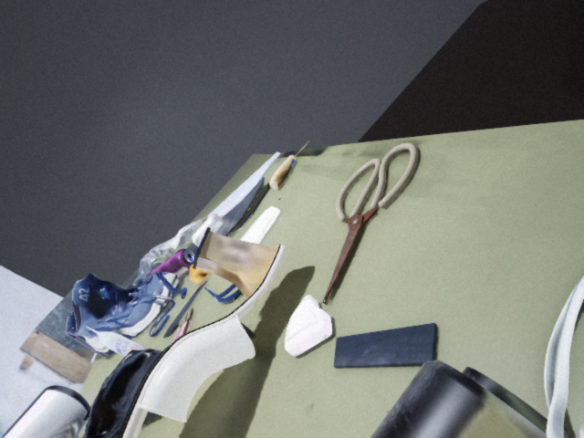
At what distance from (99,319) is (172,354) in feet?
1.914

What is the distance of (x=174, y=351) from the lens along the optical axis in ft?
0.997

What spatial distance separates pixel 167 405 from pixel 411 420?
0.212 metres

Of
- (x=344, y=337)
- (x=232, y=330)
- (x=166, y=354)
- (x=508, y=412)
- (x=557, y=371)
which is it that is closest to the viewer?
(x=508, y=412)

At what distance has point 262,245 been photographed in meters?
0.394

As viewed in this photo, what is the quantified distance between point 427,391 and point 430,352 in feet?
0.303

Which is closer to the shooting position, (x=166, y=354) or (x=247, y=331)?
(x=166, y=354)

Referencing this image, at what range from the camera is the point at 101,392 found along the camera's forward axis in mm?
465

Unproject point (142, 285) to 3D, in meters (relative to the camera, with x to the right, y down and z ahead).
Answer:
(-0.313, 0.139, 0.811)

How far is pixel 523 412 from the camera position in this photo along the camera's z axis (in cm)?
12.3

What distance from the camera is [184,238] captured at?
3.349 feet

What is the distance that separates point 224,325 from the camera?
33.7 cm

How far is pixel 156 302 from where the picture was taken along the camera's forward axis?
746 mm

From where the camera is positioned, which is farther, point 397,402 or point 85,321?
point 85,321

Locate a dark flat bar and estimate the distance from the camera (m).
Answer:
(398, 354), 0.234 m

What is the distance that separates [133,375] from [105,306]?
352 millimetres

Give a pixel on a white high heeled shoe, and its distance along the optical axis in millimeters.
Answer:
(180,370), 291 millimeters

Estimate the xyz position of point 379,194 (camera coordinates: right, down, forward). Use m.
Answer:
(0.089, -0.025, 0.394)

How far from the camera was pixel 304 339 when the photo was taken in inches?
11.96

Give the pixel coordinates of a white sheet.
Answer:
(263, 227)

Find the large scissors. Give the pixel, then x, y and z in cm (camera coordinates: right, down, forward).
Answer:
(357, 219), at (6.5, 0.0, 38.7)

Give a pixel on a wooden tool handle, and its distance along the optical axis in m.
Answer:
(277,182), 0.725 m
